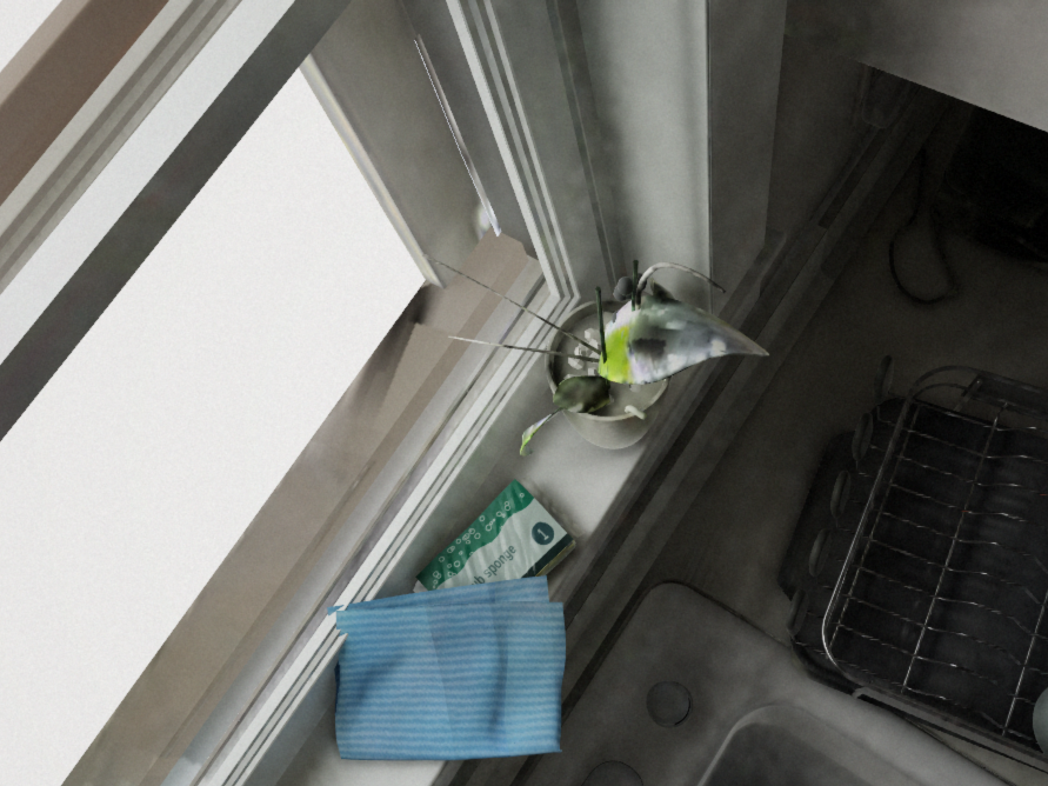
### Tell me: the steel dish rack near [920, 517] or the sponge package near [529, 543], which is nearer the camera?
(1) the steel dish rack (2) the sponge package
(2) the sponge package

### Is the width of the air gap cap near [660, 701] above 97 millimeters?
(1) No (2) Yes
(1) No

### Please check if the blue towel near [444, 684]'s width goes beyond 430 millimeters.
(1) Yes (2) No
(2) No

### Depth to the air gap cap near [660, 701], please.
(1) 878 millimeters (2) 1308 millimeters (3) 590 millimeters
(1) 878 millimeters

